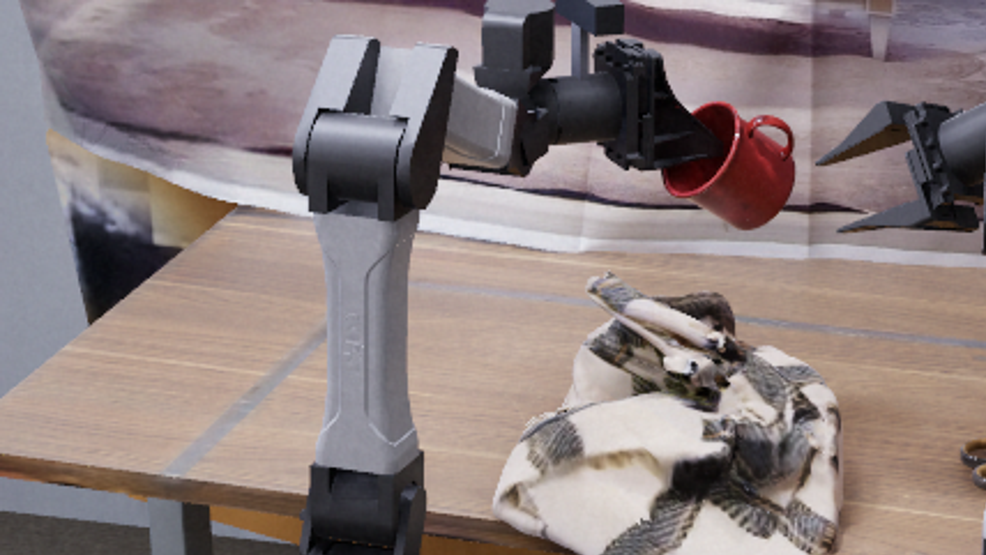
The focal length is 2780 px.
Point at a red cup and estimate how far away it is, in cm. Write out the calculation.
Position in the image: (722, 183)
Endpoints: (710, 214), (761, 115)
Size in pixels = sqrt((761 - 710)^2 + (214 - 115)^2) = 111 px
True size: about 9.6 cm
Distance = focal length * true size / size in pixels = 2780 * 9.6 / 111 = 240.4 cm
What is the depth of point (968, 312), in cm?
271.5
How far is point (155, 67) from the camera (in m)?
2.91
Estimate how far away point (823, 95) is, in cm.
273.7
